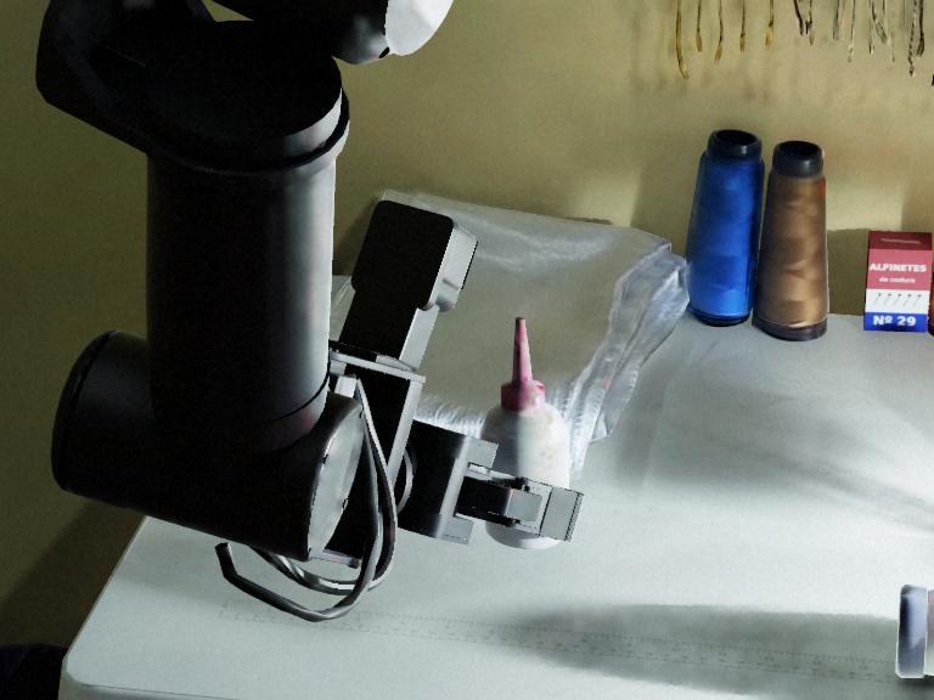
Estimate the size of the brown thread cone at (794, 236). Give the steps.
Physical size ≈ 13.5 cm
Endpoints: (789, 341), (799, 140)
Size in pixels = √((799 - 789)² + (341 - 140)²) = 201 px
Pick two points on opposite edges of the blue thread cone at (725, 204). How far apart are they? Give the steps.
Physical size ≈ 13.4 cm
Endpoints: (714, 326), (732, 129)
Size in pixels = √((732 - 714)² + (326 - 129)²) = 198 px
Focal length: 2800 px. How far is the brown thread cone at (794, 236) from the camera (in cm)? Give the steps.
Depth = focal length × physical size / size in pixels = 2800 × 13.5 / 201 = 188.1 cm
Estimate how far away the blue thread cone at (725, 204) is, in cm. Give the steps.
Depth = focal length × physical size / size in pixels = 2800 × 13.4 / 198 = 189.5 cm
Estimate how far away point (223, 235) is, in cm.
109.7
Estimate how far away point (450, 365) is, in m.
1.742
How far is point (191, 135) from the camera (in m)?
1.067
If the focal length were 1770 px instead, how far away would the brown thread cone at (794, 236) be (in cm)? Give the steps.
Depth = focal length × physical size / size in pixels = 1770 × 13.5 / 201 = 118.9 cm
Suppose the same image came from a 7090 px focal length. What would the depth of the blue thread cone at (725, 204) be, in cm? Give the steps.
Depth = focal length × physical size / size in pixels = 7090 × 13.4 / 198 = 479.8 cm
